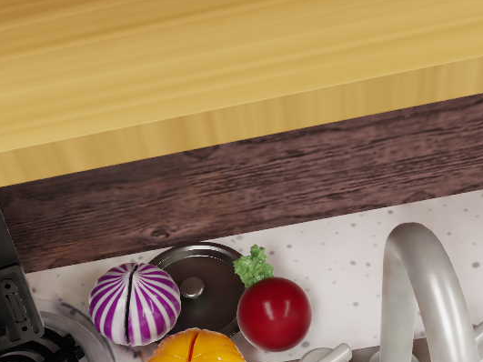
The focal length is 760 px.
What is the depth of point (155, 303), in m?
0.469
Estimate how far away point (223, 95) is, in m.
0.216
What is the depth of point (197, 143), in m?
0.223
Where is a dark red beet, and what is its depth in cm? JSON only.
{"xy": [283, 308], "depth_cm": 45.8}
